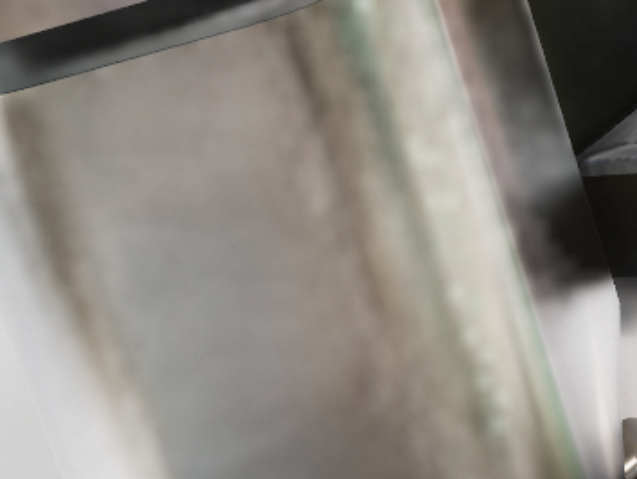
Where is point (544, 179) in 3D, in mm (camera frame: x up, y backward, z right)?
(15, -690, 58)

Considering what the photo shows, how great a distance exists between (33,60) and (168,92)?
30 mm

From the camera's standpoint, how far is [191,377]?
588 millimetres

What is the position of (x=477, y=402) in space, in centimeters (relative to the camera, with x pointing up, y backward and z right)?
(-3.6, -59.1, 3.5)

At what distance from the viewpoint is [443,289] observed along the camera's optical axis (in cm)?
58.3

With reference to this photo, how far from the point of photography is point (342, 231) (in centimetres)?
57.3

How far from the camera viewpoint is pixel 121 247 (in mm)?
579

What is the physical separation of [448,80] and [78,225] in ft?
0.283

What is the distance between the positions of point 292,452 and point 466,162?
7.4 centimetres

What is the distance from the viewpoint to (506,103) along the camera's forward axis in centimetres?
64.6

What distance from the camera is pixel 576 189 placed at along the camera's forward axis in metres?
0.763

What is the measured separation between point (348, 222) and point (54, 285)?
0.217 ft

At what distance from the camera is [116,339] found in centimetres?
58.7

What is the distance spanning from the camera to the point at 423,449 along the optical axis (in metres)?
0.589

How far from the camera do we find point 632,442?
71.0cm

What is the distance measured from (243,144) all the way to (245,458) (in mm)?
73

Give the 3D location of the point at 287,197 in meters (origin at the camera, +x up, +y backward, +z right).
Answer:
(0.009, -0.571, -0.007)
